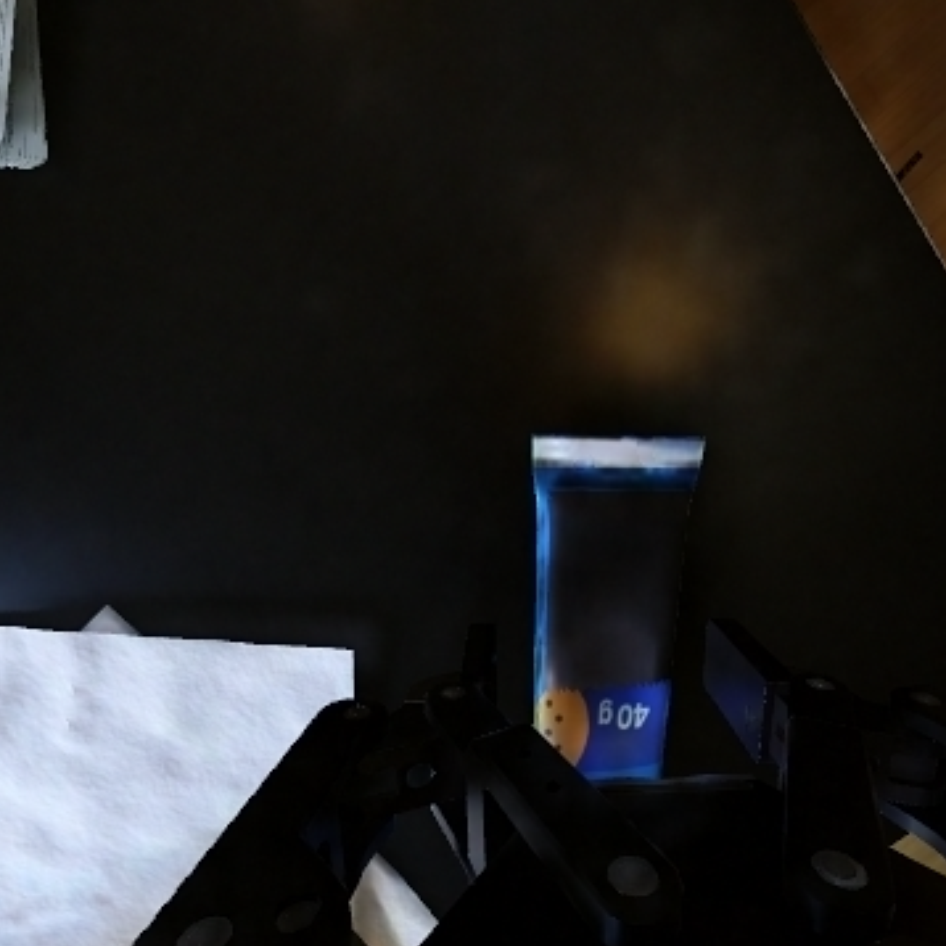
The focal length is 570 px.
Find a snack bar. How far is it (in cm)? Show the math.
Pixel: (624, 672)
Edges: (536, 605), (678, 608)
Size in the image = √((678 - 536)² + (608 - 605)²) = 142 px
Real size ≈ 4.2 cm
Depth = focal length · real size / size in the image = 570 · 4.2 / 142 = 16.9 cm
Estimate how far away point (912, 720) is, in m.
0.111
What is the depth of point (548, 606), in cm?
16.8
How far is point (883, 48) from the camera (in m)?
0.793
